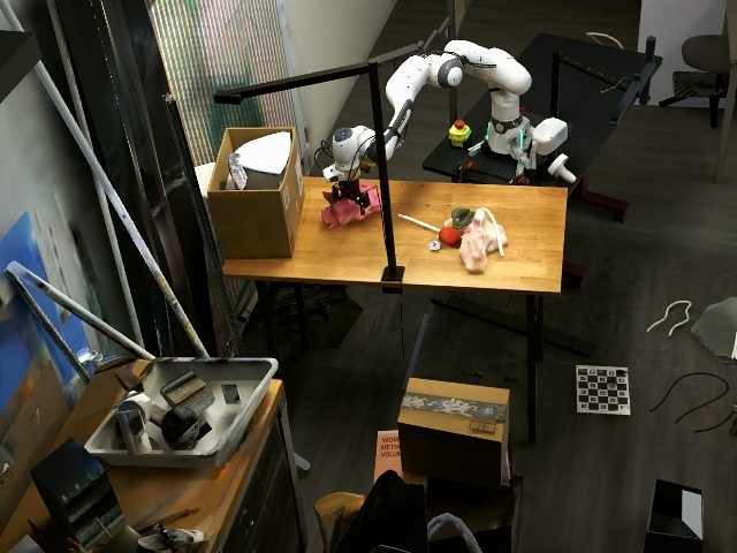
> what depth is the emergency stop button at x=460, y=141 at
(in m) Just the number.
4.54
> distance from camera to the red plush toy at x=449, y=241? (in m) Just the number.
3.99
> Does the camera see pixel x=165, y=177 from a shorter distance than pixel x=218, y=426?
No
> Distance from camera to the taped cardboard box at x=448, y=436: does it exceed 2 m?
Yes
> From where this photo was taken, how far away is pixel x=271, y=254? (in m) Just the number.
4.04
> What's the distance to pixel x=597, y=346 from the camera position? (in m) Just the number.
4.82
